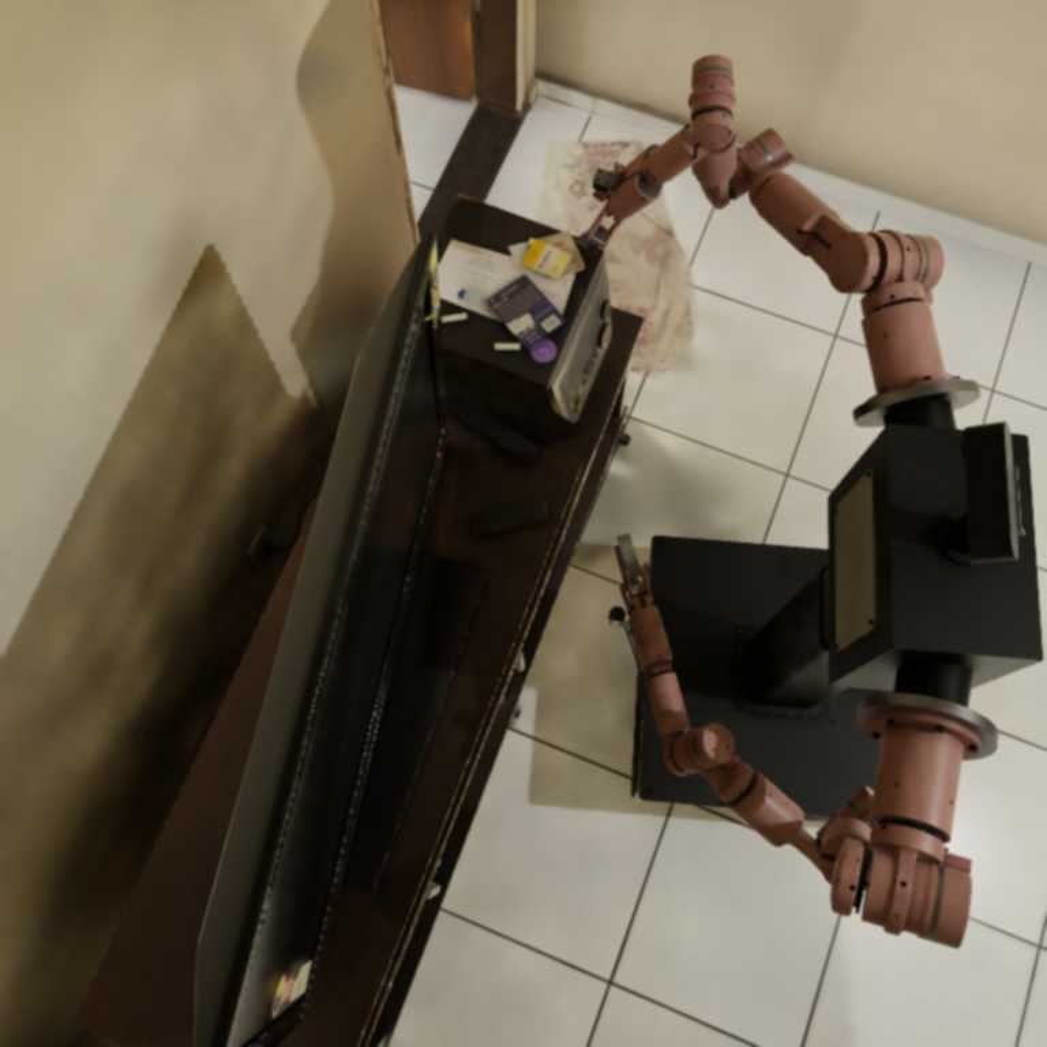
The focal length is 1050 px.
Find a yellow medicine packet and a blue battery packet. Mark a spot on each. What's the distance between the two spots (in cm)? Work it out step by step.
Yellow medicine packet: at (540, 251), depth ≈ 181.2 cm
Blue battery packet: at (520, 300), depth ≈ 178.0 cm
Gap across the image ≈ 9.8 cm
Depth gap = 181.2 − 178.0 = 3.2 cm
Distance = √(gap across the image² + depth gap²) = √(9.8² + 3.2²) = 10.3 cm
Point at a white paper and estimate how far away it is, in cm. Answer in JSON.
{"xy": [472, 266], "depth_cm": 181.6}
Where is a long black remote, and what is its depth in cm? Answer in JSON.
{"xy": [462, 415], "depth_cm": 195.9}
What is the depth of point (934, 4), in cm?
228.4
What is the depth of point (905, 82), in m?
2.501
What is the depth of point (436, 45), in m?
2.852
